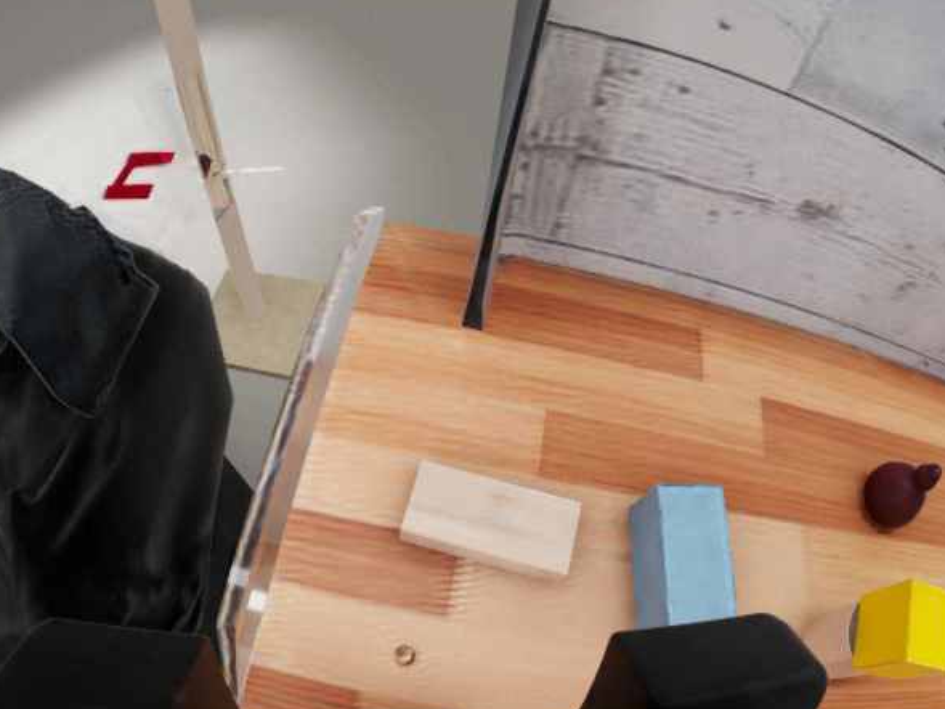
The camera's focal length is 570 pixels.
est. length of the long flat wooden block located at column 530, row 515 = 6.0 cm
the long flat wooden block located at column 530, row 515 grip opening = 3.0 cm
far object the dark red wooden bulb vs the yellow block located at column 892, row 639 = the dark red wooden bulb
